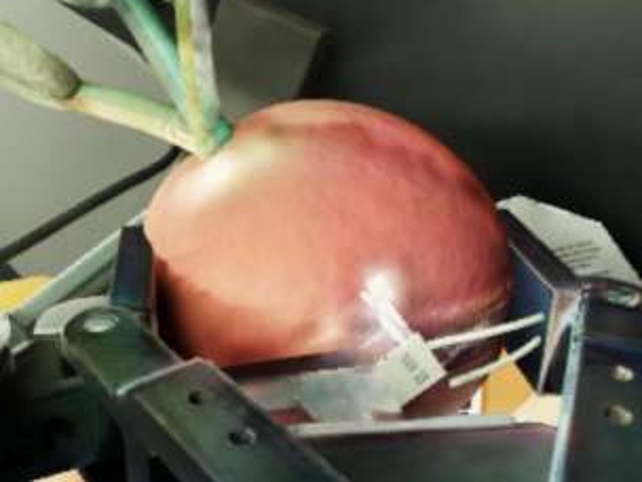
- Does the spot at pixel (395, 204) lie farther from the camera than the spot at pixel (640, 62)? Reply YES or NO.
- NO
- How much further from the lens than the spot at pixel (58, 406) is the spot at pixel (20, 110)? Roughly is fine.
- 1.68 meters
- What's the distance from my viewpoint to the spot at pixel (564, 290)? Roughly is fine.
- 0.14 meters
- Is the spot at pixel (148, 7) more than 0.062 meters from where the picture was taken? Reply YES or NO.
- YES
- Can you tell how far the spot at pixel (155, 187) is from the camera? Roughly is fine.
- 1.65 meters
- I'm wondering how far the spot at pixel (20, 110) is from the spot at pixel (640, 62). Roughly is fine.
- 1.82 meters
